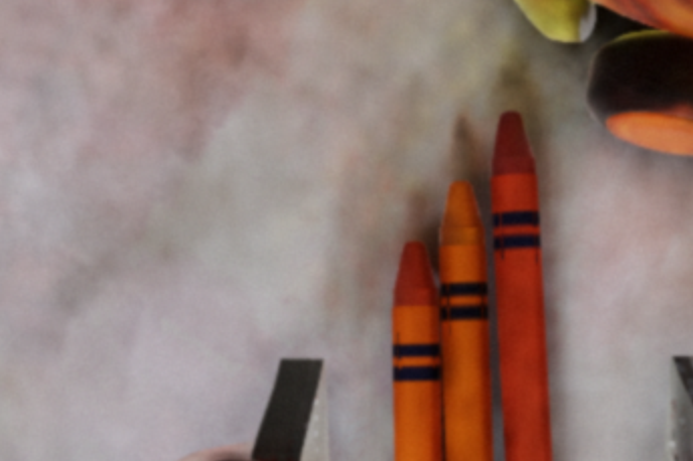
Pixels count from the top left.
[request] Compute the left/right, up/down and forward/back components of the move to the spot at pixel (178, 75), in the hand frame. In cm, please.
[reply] left 5 cm, then up 4 cm, then forward 3 cm
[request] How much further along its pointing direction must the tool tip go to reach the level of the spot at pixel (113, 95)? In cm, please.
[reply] 3 cm
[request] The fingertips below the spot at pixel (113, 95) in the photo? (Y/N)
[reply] Y
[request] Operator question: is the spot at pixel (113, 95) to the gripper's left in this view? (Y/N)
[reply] Y
